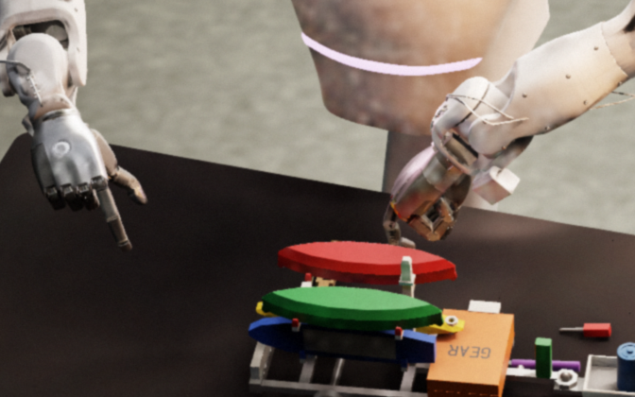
Measured from the camera, the point at (3, 87) is 4.3 metres away.
From the look of it, the point at (405, 148) is 4.8 metres from the camera.
The range from the camera to the trailer at (476, 374) is 4.3 metres.
The scene depth at the green canoe at (406, 314) is 4.3 metres.
As the crow flies, the point at (79, 263) to the red canoe at (352, 260) is 0.5 metres.
The distance between the camera and the point at (588, 299) comes out to 4.5 metres.
The distance from the thick blue cylinder at (634, 354) to the green canoe at (406, 314) is 0.3 metres.
